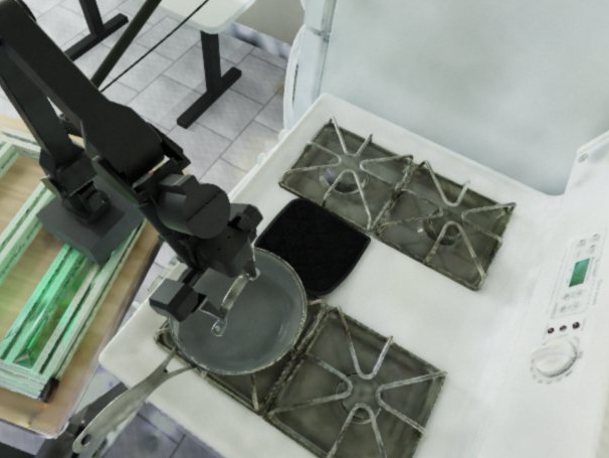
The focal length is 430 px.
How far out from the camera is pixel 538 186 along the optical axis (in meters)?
0.971

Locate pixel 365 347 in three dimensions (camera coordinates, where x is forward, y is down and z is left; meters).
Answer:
(0.746, 0.206, -0.105)

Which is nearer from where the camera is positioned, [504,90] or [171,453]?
[504,90]

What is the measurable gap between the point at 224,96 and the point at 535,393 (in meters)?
2.105

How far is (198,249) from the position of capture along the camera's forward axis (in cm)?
50.1

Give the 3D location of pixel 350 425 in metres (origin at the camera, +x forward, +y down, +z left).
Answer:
(0.673, 0.310, -0.071)

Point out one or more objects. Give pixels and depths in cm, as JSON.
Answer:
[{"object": "oven knob", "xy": [554, 358], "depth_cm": 51.9}, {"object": "frying pan", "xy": [116, 418], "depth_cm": 51.8}, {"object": "stove grate", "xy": [305, 404], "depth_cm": 63.2}]

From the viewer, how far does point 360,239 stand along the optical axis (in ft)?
2.721

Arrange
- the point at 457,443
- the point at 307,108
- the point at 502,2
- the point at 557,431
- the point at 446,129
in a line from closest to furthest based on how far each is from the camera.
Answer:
1. the point at 557,431
2. the point at 457,443
3. the point at 502,2
4. the point at 446,129
5. the point at 307,108

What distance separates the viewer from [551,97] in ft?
2.689

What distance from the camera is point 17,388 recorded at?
0.685m

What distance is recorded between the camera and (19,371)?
2.291 feet

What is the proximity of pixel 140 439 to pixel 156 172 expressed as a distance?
128.3cm

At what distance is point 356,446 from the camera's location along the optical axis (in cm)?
66.2

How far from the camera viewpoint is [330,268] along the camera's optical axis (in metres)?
0.787

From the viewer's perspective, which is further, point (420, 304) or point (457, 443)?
point (420, 304)

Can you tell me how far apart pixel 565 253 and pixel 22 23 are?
2.477 feet

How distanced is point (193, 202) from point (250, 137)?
1.792 meters
